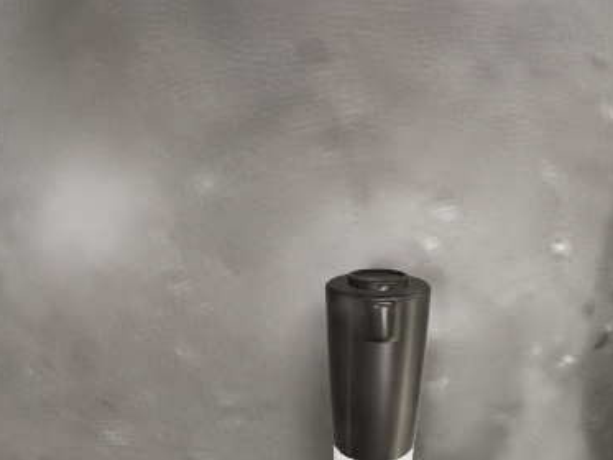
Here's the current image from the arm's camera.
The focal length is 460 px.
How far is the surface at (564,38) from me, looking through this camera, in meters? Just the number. 0.081
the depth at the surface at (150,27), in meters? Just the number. 0.081
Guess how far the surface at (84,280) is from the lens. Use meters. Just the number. 0.087
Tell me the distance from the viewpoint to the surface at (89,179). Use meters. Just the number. 0.084
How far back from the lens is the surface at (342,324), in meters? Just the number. 0.072
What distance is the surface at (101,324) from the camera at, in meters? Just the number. 0.088
